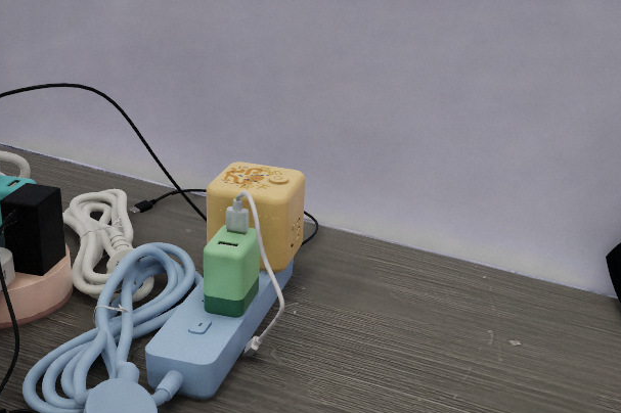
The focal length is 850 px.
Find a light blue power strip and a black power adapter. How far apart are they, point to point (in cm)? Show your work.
Light blue power strip: pixel (179, 346), depth ~ 49.8 cm
Black power adapter: pixel (37, 239), depth ~ 54.5 cm
Gap across the image ~ 12.0 cm
Depth gap = 54.5 - 49.8 = 4.7 cm
Straight-line distance = sqrt(gap across the image**2 + depth gap**2) = sqrt(12.0**2 + 4.7**2) = 12.9 cm
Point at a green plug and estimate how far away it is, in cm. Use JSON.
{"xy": [232, 245], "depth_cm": 51.9}
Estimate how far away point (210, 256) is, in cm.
51.0
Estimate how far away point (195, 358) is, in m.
0.488
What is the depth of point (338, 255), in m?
0.680
